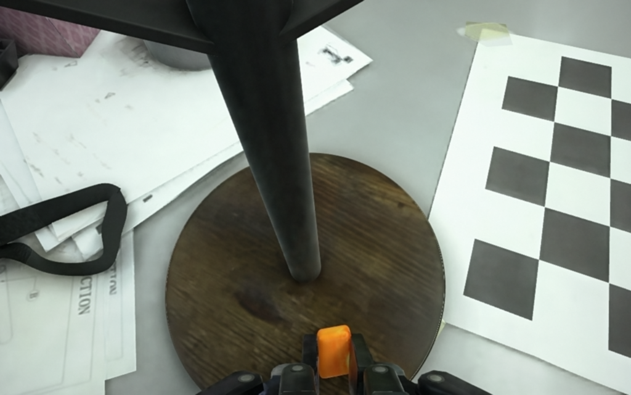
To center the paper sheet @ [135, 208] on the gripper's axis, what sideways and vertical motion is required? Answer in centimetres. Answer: It's 14 centimetres left and 7 centimetres up in the gripper's frame.
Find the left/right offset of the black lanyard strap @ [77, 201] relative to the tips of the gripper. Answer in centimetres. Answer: Estimate: 17 centimetres left.
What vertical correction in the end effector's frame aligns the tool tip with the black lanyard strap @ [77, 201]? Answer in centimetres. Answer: You'd move 8 centimetres up.
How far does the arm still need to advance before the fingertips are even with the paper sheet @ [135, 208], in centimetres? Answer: Looks like 7 centimetres.
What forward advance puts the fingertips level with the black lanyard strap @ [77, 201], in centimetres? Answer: Around 7 centimetres forward.
